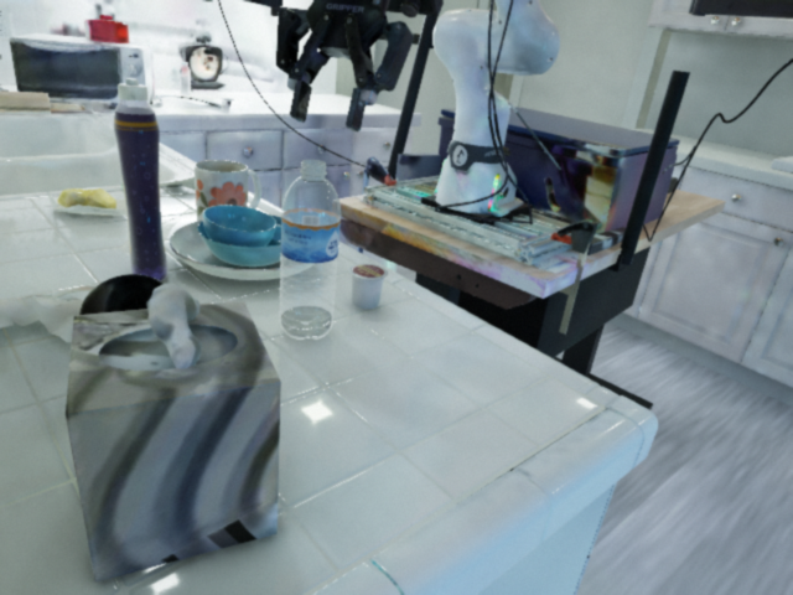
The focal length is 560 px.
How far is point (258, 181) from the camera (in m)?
0.96
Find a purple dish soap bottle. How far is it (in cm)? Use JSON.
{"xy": [138, 136], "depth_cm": 64.0}
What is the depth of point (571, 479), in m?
0.48
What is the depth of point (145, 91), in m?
0.65
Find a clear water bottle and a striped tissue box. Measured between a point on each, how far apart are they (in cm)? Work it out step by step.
Clear water bottle: pixel (304, 224), depth: about 56.7 cm
Striped tissue box: pixel (201, 469), depth: about 33.8 cm
Gap across the image: about 17.8 cm
Depth gap = 56.7 - 33.8 = 22.9 cm
Total distance = sqrt(gap across the image^2 + depth gap^2) = sqrt(17.8^2 + 22.9^2) = 29.0 cm
